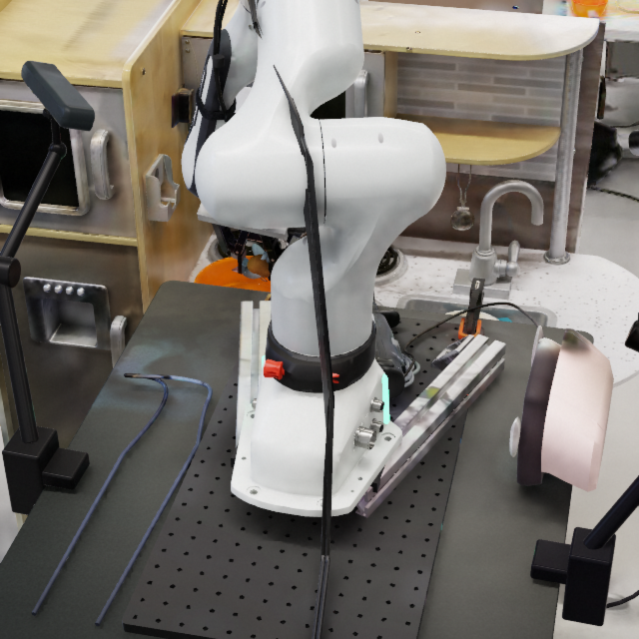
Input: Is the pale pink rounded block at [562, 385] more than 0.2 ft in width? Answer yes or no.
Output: Yes
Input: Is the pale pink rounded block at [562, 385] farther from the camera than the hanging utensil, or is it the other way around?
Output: The hanging utensil
